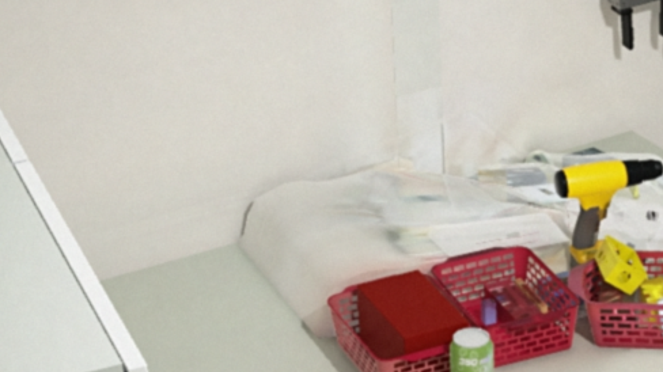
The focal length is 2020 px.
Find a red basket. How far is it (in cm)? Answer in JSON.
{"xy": [506, 352], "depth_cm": 324.5}
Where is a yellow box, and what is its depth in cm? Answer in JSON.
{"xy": [616, 264], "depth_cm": 324.5}
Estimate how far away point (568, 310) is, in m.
3.202
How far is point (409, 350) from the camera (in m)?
3.109
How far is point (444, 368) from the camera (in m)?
3.137
